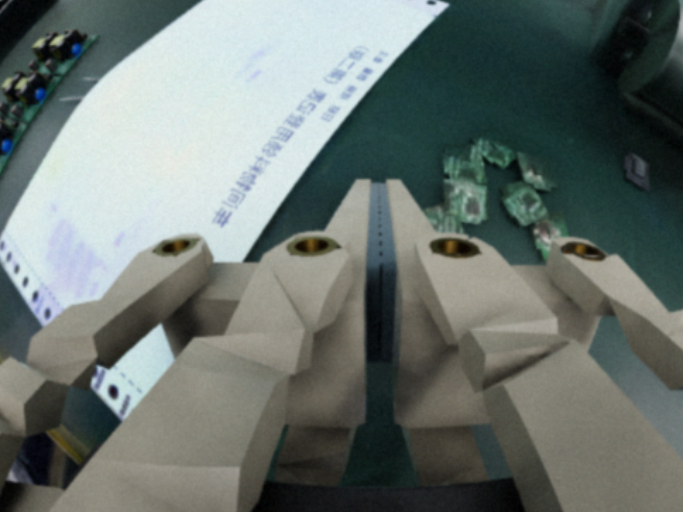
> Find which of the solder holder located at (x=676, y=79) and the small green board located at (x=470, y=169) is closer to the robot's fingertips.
small green board
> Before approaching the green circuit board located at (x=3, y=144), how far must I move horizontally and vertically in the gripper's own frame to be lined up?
left 227 mm; up 48 mm
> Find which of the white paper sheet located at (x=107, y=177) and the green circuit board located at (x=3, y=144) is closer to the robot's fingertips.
white paper sheet
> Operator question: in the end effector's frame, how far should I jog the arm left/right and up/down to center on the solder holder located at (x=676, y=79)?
right 130 mm; up 62 mm
